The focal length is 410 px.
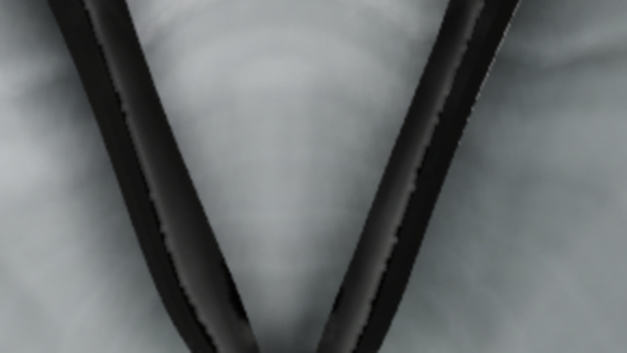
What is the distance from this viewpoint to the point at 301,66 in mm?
70

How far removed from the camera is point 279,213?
0.273 ft

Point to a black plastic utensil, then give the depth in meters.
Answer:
(150,165), 0.058 meters

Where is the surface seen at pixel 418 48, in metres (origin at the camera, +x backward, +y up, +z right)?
(-0.066, 0.021, 0.015)

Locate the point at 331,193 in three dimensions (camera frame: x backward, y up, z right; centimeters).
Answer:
(-8.3, -0.3, 0.2)

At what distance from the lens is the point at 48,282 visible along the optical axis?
58 millimetres

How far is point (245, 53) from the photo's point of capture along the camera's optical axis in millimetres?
68

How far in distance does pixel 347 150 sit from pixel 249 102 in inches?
0.80

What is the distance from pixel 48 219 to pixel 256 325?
0.056 m

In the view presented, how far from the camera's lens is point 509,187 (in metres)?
0.066

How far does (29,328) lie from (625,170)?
0.076 meters

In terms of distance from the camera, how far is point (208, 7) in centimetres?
6.2

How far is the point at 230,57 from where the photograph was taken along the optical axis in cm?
6.7

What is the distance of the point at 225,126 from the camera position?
2.89 inches
